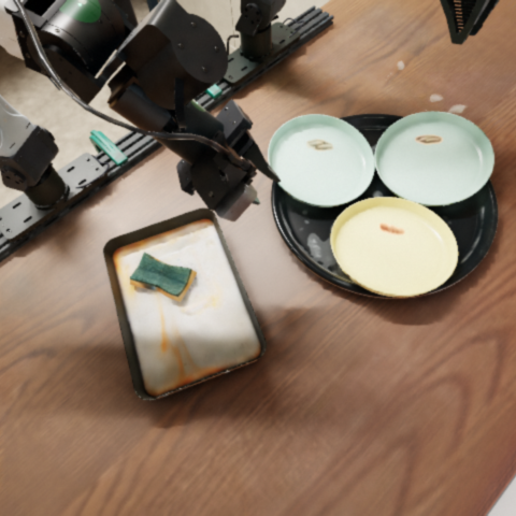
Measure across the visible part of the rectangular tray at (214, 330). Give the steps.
Real span ≈ 26.1 cm
Edge pixels: (146, 226), (206, 380)
Span in pixels = √((206 − 146)² + (380 − 226)²) = 165 px
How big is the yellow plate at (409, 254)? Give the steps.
Real span ≈ 18.6 cm
Edge pixels: (336, 218), (450, 275)
Span in pixels = √((450 − 336)² + (275 − 218)²) = 127 px
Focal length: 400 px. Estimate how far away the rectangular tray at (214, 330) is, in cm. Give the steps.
Distance from the camera = focal length × real span / span in pixels = 400 × 26.1 / 165 = 63.3 cm
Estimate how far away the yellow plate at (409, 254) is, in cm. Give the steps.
Distance from the camera = focal length × real span / span in pixels = 400 × 18.6 / 127 = 58.6 cm
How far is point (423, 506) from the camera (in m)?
0.489
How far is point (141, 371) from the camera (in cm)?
56.8
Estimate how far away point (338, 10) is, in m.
0.927
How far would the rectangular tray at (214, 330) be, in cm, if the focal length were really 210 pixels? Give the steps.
Distance from the camera = focal length × real span / span in pixels = 210 × 26.1 / 165 = 33.2 cm
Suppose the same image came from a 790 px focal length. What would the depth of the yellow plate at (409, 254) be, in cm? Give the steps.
Distance from the camera = focal length × real span / span in pixels = 790 × 18.6 / 127 = 115.7 cm
